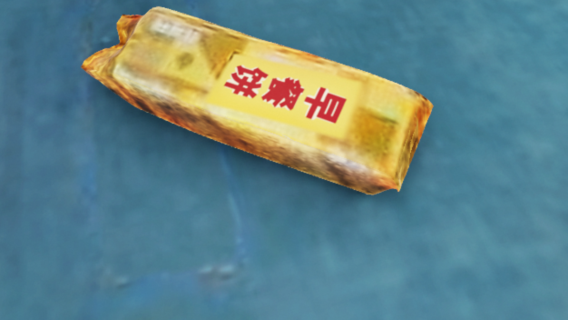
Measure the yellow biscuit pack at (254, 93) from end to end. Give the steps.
Real size ≈ 18.2 cm
Edge pixels: (116, 45), (415, 150)
Apparent size = √((415 - 116)² + (150 - 45)²) = 317 px
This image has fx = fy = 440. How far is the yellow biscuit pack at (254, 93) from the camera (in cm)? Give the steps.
Depth = focal length · real size / apparent size = 440 · 18.2 / 317 = 25.3 cm
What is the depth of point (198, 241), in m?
0.243
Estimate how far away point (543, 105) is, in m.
0.302
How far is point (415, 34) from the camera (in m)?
0.326
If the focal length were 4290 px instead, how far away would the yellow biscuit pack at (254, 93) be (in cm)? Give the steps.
Depth = focal length · real size / apparent size = 4290 · 18.2 / 317 = 246.3 cm
